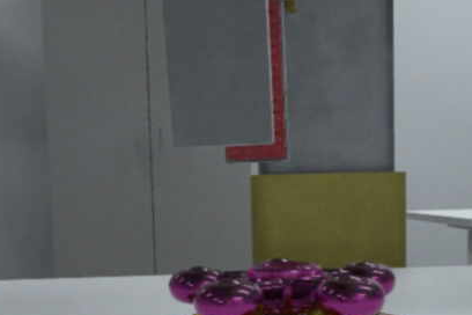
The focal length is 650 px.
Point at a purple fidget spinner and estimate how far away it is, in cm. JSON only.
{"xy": [211, 303], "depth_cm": 17.2}
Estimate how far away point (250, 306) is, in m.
0.174
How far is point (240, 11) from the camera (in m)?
0.144
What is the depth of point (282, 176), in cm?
57.7
